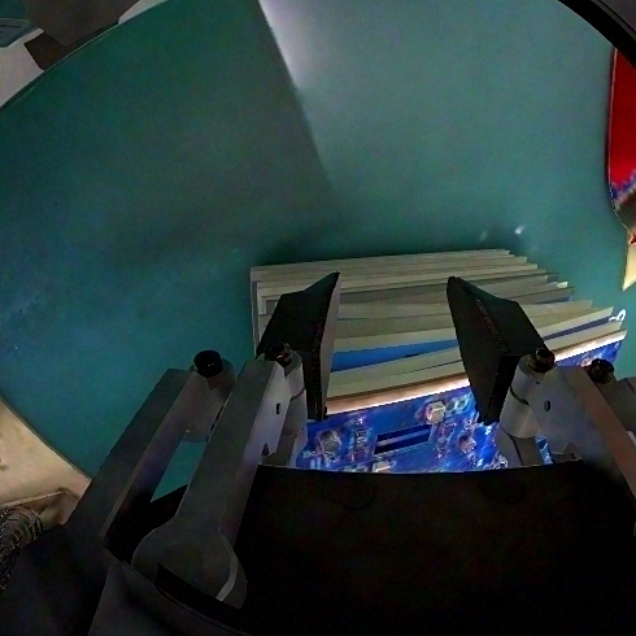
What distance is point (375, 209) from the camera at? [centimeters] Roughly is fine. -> 20 cm
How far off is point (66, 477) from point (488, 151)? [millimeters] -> 377 mm
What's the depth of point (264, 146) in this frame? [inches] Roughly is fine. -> 7 in
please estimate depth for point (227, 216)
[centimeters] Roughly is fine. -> 18 cm
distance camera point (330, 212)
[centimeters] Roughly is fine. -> 19 cm
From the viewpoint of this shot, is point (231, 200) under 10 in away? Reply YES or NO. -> YES
